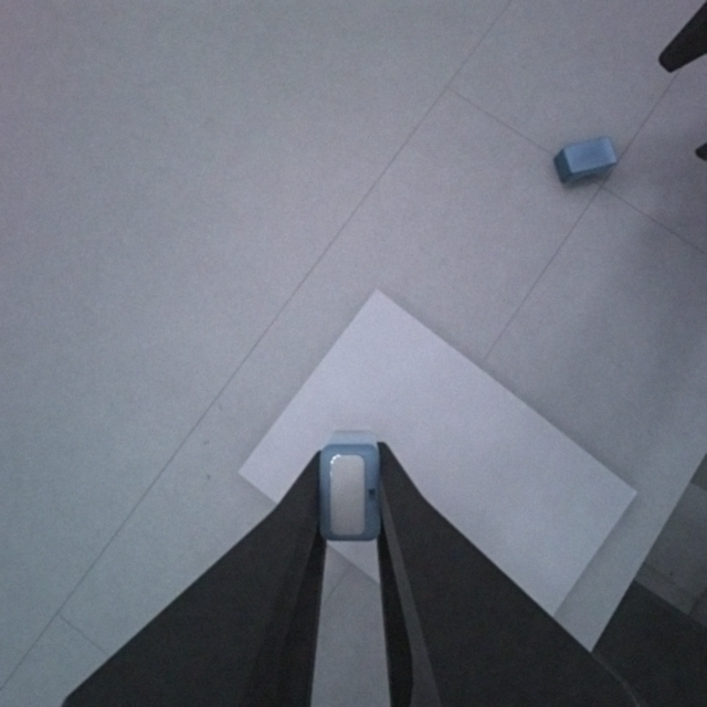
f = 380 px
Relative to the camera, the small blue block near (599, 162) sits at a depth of 7 inches.
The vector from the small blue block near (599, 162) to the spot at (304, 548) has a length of 8 inches.
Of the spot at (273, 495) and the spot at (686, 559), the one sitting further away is the spot at (686, 559).
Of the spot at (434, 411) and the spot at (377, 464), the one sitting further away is the spot at (434, 411).
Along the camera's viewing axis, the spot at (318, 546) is 4 inches out.
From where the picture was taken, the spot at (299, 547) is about 3 inches away.
